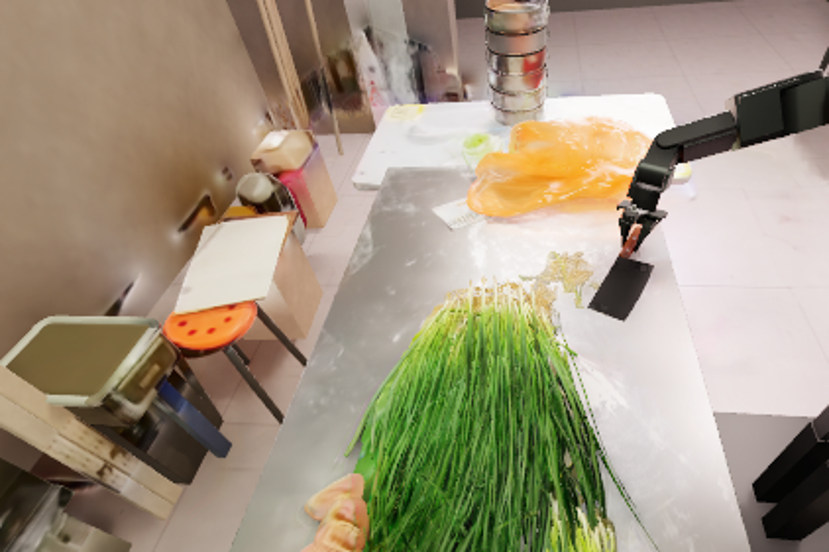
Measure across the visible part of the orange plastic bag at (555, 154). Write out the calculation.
Real span ≈ 22.4 cm
Endpoints: (549, 120), (565, 201)
Span in the image = sqrt((565 - 549)^2 + (201 - 120)^2) = 83 px
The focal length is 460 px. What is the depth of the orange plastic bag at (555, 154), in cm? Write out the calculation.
Depth = focal length * real span / span in the image = 460 * 22.4 / 83 = 124.1 cm
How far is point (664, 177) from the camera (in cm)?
96.6
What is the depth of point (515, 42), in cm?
146.8
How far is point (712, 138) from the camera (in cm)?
93.8
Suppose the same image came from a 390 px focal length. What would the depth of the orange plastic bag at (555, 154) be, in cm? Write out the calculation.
Depth = focal length * real span / span in the image = 390 * 22.4 / 83 = 105.3 cm
